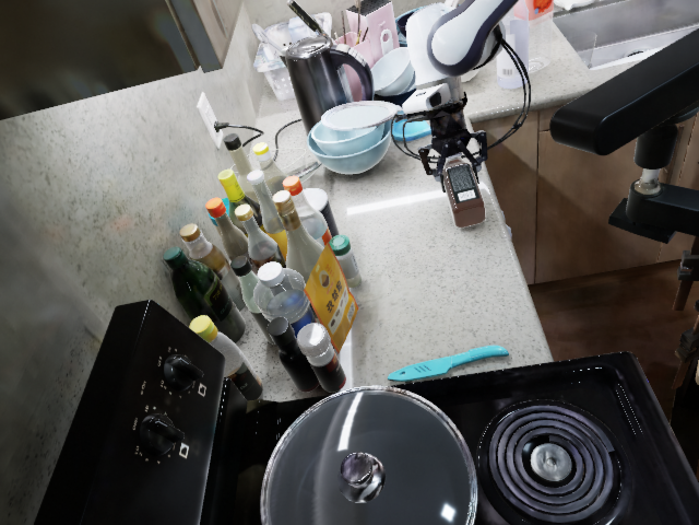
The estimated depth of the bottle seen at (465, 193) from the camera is 103.0 cm.
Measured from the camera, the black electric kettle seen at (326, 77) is 129.1 cm away.
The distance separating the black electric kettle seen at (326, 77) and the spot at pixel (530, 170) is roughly 65.5 cm.
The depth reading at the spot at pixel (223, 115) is 131.7 cm.
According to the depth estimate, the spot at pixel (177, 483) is 56.7 cm from the camera.
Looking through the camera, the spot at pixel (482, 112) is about 135.1 cm away.
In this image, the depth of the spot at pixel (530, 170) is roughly 151.0 cm.
